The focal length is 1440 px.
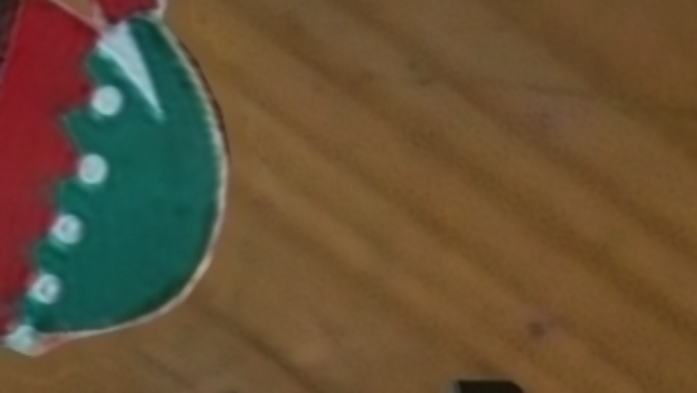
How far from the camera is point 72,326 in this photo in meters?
0.225

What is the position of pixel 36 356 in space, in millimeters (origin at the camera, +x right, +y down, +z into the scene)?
(-49, 25, 225)

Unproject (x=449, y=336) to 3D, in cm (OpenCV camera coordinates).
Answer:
(1.6, 2.2, 22.8)

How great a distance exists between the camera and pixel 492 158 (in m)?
0.229

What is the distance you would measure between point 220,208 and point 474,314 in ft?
0.142

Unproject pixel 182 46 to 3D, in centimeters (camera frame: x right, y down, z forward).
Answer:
(-2.6, -2.4, 22.8)

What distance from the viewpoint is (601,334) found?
229 mm

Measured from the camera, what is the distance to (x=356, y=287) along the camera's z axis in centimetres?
22.8

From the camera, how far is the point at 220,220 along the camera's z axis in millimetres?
227

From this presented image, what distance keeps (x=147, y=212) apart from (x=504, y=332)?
59mm

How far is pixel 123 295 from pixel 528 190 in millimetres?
66

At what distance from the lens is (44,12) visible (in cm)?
22.7

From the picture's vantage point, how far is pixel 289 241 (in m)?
0.227

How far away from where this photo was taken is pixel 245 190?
0.746 feet

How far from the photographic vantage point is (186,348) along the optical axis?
0.226m
